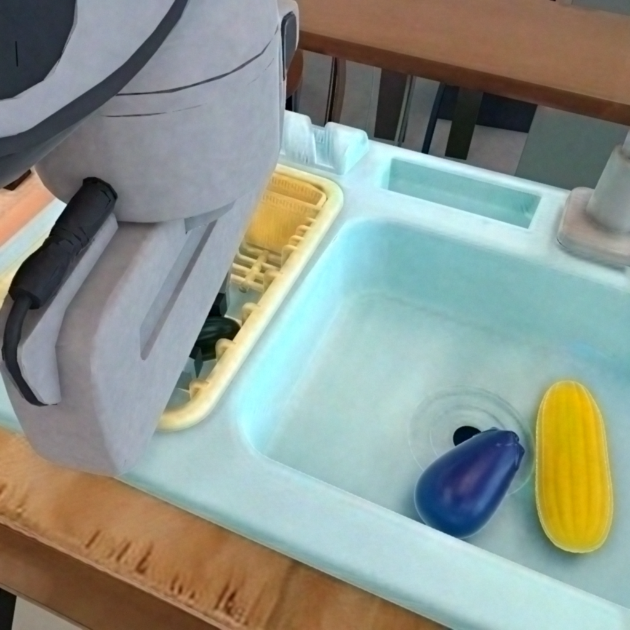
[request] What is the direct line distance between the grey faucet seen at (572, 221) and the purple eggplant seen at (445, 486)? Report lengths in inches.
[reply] 6.6 inches.
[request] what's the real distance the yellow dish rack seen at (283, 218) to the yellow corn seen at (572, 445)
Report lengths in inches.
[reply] 7.6 inches.
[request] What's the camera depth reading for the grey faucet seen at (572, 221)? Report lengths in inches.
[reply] 13.6 inches.
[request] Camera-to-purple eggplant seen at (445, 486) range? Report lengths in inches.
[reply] 10.8 inches.
